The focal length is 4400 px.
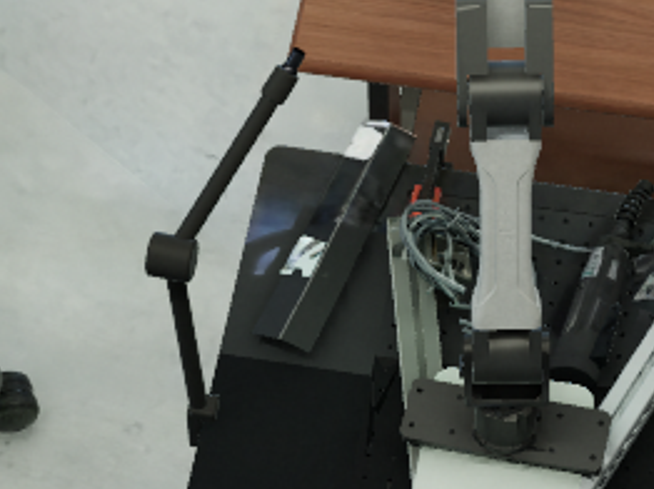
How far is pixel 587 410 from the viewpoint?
4.297 metres

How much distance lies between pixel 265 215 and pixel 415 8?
11.25 inches

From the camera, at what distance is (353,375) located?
4.412 metres

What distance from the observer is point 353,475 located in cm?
433.5

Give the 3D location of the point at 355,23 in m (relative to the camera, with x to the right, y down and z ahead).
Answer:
(0.030, -0.231, 4.609)

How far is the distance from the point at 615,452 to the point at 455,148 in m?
1.123

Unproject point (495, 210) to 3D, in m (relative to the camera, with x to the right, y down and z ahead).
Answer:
(0.158, -0.032, 4.128)

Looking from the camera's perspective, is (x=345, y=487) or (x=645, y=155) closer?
(x=345, y=487)

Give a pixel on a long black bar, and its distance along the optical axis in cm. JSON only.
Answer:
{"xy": [308, 298], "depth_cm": 444.2}

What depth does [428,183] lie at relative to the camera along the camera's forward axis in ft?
14.739

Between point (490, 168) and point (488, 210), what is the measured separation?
0.044 meters

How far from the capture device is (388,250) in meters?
4.492

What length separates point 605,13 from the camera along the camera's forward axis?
4.607 metres

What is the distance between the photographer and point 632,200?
14.655ft

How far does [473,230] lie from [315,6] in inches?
13.34

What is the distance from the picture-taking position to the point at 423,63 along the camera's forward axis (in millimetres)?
4579

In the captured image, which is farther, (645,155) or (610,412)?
(645,155)
